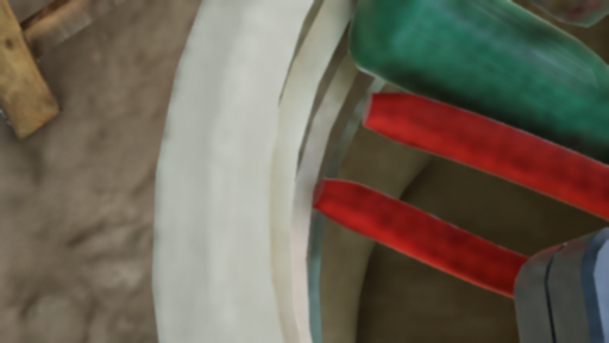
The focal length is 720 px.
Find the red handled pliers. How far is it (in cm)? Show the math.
Position in the image: (531, 163)
Edges: (483, 171), (501, 122)
Span in the image = sqrt((501 - 483)^2 + (171 - 122)^2) = 52 px
True span ≈ 1.3 cm
Distance from the camera = focal length * true span / span in the image = 720 * 1.3 / 52 = 18.0 cm
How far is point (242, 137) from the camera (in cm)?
13.6
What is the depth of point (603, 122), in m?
0.188
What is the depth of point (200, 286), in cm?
12.3
